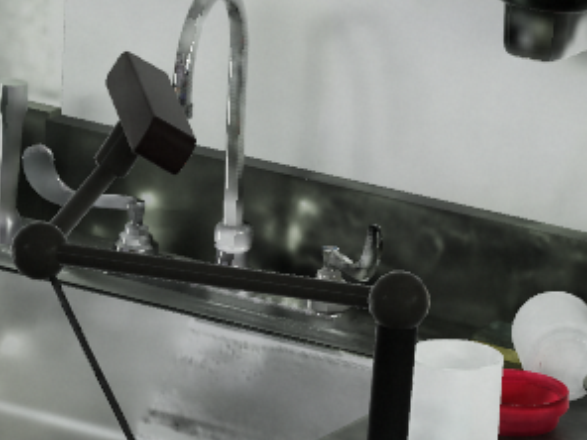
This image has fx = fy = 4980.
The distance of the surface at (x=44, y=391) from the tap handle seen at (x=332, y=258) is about 0.3 metres.
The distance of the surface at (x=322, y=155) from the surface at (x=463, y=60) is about 0.2 metres.
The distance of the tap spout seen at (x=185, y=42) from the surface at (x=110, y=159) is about 0.7 metres.
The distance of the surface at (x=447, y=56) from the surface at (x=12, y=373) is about 0.5 metres.
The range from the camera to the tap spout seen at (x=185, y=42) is 4.2 metres.
